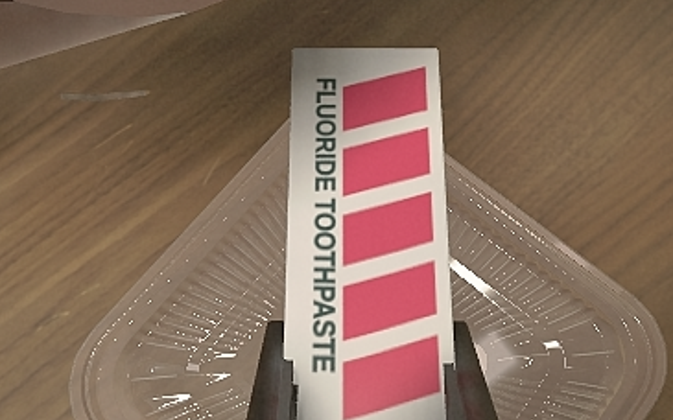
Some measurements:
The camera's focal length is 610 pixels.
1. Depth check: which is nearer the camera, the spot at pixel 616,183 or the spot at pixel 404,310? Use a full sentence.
Out of the spot at pixel 616,183 and the spot at pixel 404,310, closest to the camera is the spot at pixel 404,310.
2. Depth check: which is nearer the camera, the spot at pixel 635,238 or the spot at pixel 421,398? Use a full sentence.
Out of the spot at pixel 635,238 and the spot at pixel 421,398, closest to the camera is the spot at pixel 421,398.
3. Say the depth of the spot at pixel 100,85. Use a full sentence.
The camera is separated from the spot at pixel 100,85 by 10.8 in.
